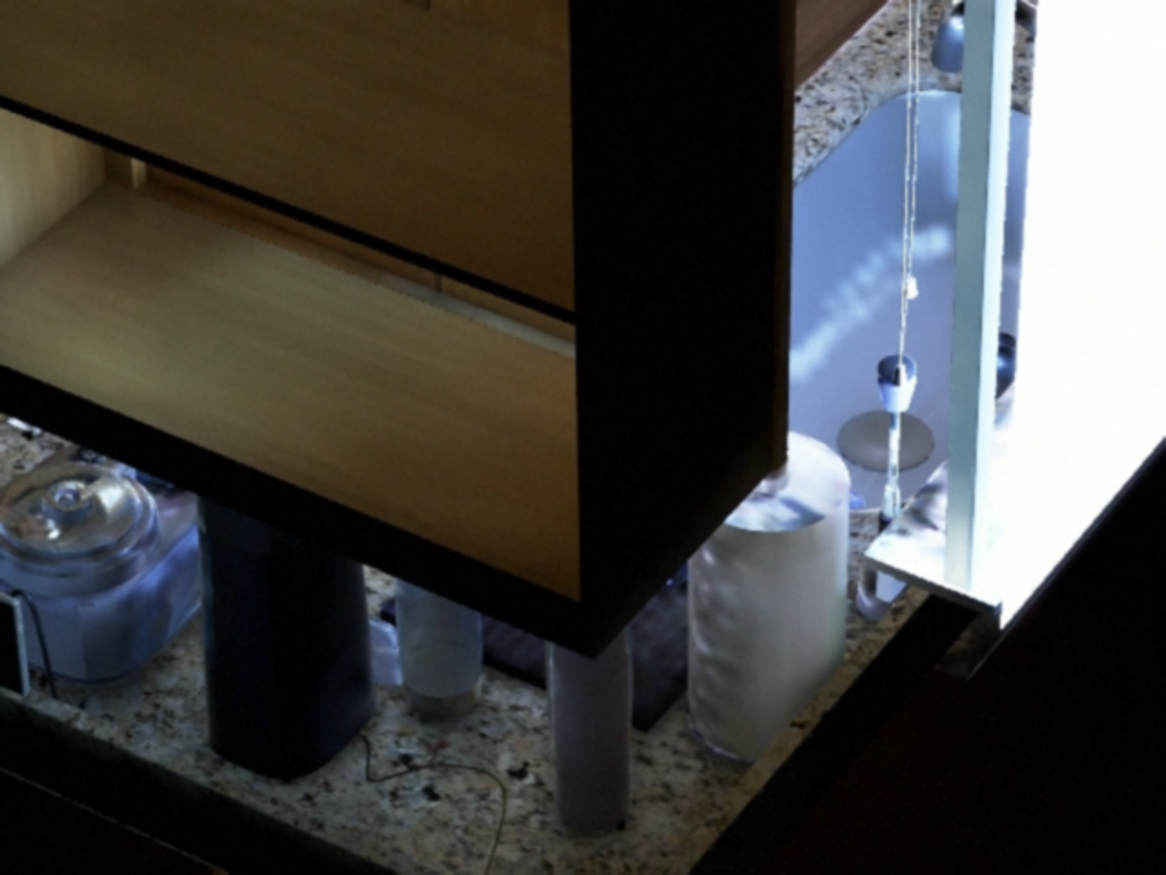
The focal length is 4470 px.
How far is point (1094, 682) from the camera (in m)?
5.61
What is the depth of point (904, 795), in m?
5.45
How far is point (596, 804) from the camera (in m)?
4.25
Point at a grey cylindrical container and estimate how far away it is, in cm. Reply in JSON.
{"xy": [580, 746], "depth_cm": 419.9}
